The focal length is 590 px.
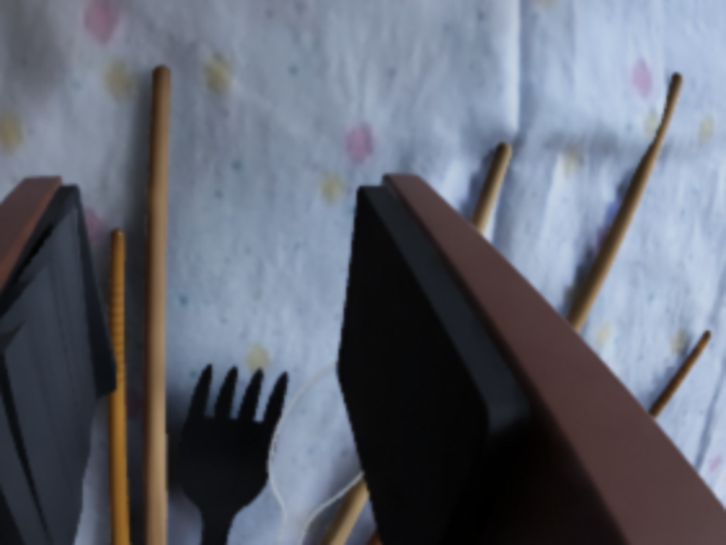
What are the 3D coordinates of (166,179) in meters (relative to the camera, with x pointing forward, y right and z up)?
(0.134, -0.046, 0.022)

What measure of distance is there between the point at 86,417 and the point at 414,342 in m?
0.036

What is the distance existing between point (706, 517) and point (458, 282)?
0.082ft

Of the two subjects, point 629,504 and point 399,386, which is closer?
point 629,504

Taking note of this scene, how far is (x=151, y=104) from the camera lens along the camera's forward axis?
0.128 meters

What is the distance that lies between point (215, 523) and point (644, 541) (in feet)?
0.536

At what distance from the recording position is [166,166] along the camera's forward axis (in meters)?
0.133

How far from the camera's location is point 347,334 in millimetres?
68

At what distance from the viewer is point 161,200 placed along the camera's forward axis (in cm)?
13.4

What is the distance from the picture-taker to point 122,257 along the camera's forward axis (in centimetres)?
13.7

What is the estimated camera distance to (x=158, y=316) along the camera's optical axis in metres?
0.143

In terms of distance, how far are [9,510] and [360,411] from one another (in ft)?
0.125

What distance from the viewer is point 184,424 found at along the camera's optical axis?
155mm

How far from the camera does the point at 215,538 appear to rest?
16.5 cm

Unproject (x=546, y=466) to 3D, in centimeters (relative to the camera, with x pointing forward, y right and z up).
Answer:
(3.2, 1.1, -1.1)
